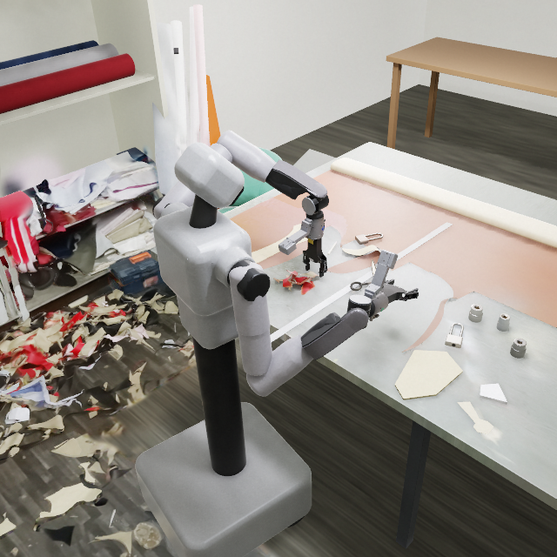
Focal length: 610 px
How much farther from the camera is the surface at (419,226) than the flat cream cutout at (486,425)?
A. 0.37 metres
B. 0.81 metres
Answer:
B.
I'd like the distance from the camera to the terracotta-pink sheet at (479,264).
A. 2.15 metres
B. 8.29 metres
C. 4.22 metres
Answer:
A.
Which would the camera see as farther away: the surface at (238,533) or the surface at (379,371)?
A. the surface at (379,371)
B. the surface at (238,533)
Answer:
B.
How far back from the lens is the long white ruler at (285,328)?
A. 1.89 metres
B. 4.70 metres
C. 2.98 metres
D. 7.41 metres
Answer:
A.
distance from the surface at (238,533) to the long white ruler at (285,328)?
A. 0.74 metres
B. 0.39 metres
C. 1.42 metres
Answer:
A.
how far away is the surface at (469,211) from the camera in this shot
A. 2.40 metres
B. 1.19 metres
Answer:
A.
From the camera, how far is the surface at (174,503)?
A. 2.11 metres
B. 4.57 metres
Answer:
A.
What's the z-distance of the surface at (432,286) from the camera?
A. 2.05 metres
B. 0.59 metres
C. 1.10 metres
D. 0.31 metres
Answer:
A.
